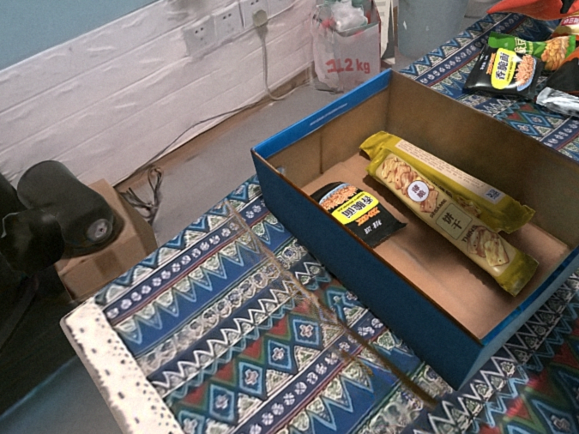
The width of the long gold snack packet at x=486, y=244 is 0.041 metres.
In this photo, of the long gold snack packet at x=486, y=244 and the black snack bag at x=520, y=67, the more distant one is the black snack bag.
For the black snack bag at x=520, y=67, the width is 0.103 metres.
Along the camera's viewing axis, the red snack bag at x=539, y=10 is 0.666 metres out.
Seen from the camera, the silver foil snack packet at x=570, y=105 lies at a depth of 0.634 metres.
